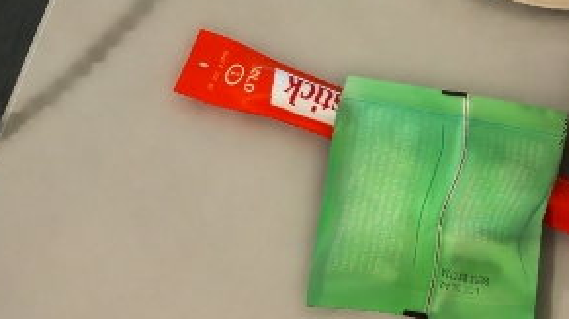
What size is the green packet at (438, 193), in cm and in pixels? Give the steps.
Actual size: about 9.8 cm
Edges: (418, 318), (456, 91)
Apparent size = sqrt((456 - 418)^2 + (318 - 91)^2) = 230 px
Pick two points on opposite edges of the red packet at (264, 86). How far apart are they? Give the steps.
Actual size: about 7.1 cm
Edges: (187, 59), (336, 112)
Apparent size = sqrt((336 - 187)^2 + (112 - 59)^2) = 158 px
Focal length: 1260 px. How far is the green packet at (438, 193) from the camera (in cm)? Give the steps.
Distance = focal length * actual size / apparent size = 1260 * 9.8 / 230 = 53.7 cm
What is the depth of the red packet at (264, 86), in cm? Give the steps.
Distance = focal length * actual size / apparent size = 1260 * 7.1 / 158 = 56.6 cm
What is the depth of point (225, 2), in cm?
58.2
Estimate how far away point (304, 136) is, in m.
0.551
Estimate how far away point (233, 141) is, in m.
0.552
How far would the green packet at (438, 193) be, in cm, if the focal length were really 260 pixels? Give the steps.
Distance = focal length * actual size / apparent size = 260 * 9.8 / 230 = 11.1 cm
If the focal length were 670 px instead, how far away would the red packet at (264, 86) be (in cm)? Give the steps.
Distance = focal length * actual size / apparent size = 670 * 7.1 / 158 = 30.1 cm
